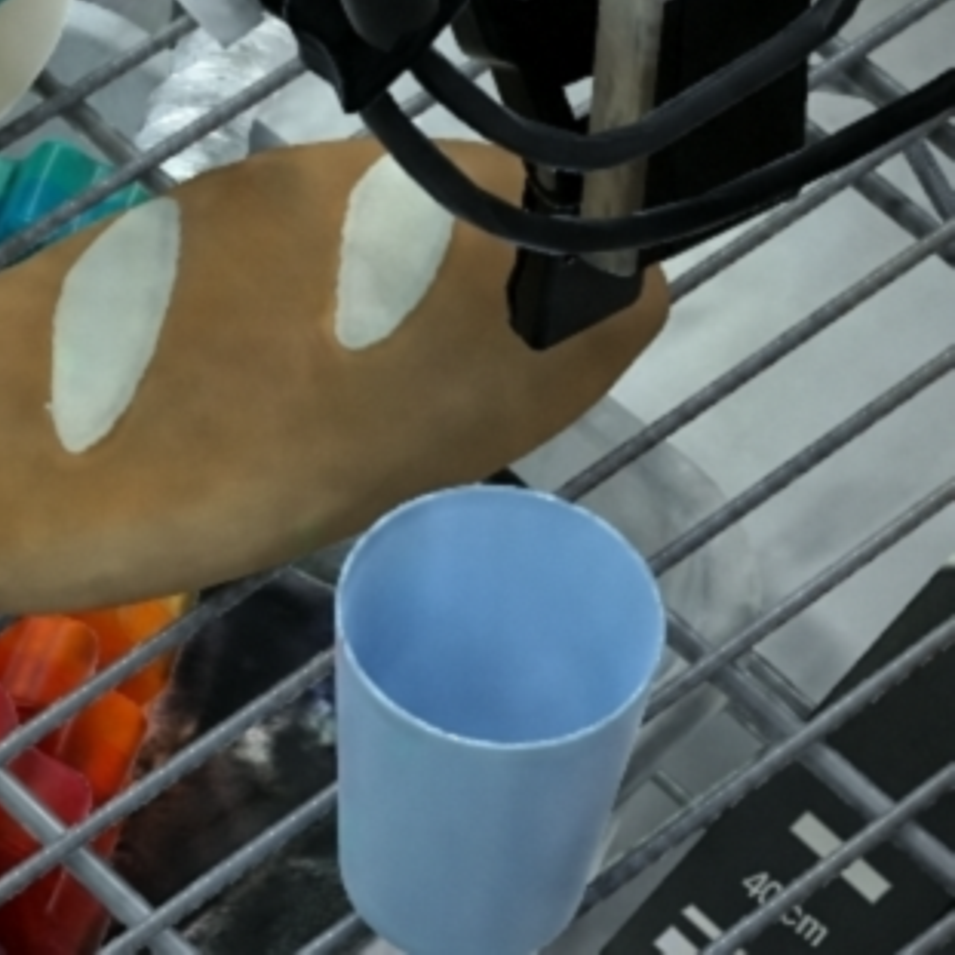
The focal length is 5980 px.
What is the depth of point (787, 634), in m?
1.884
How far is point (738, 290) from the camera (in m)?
1.978
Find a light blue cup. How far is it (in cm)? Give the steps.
Position in the image: (502, 618)
Edge pixels: (338, 720), (641, 720)
Span in pixels = 641 − 338 = 303 px
Physical span ≈ 4.5 cm
Distance from the camera = focal length × physical span / span in pixels = 5980 × 4.5 / 303 = 88.8 cm
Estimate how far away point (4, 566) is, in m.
0.935
